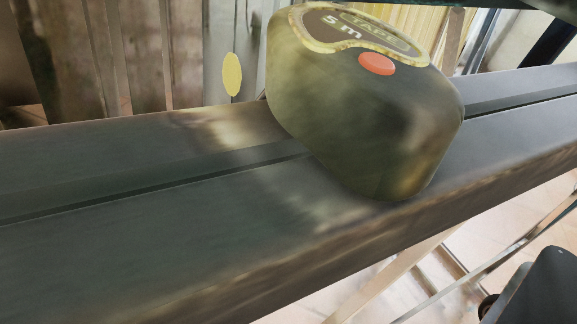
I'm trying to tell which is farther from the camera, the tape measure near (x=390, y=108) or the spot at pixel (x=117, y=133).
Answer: The spot at pixel (x=117, y=133)
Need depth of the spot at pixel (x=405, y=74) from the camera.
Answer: 92 millimeters
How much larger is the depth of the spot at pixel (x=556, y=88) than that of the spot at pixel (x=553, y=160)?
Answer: 50 millimeters
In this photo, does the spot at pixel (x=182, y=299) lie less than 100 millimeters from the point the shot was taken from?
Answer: Yes
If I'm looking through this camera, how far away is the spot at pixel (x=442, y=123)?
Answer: 80 millimeters
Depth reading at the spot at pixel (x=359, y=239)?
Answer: 94 millimeters
